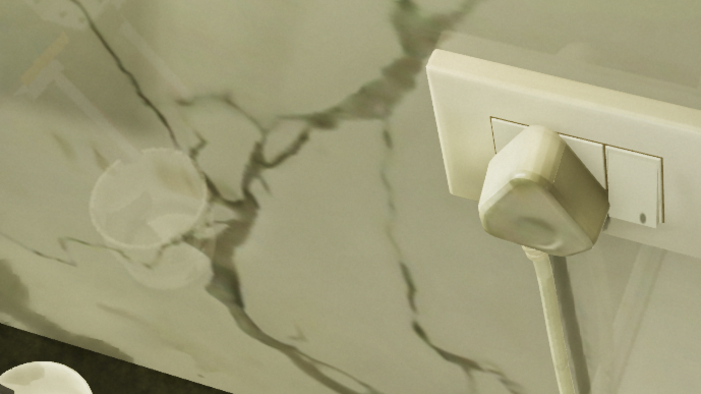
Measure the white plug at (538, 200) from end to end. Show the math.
Actual size ≈ 5.0 cm
Endpoints: (496, 154), (584, 251)
Size in pixels = √((584 - 496)² + (251 - 154)²) = 131 px
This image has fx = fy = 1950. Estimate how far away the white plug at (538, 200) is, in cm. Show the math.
Depth = focal length · actual size / size in pixels = 1950 · 5.0 / 131 = 74.4 cm
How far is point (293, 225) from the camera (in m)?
0.906
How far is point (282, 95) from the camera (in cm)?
81.1
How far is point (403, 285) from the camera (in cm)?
91.4
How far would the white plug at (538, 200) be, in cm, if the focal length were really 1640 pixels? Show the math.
Depth = focal length · actual size / size in pixels = 1640 · 5.0 / 131 = 62.6 cm
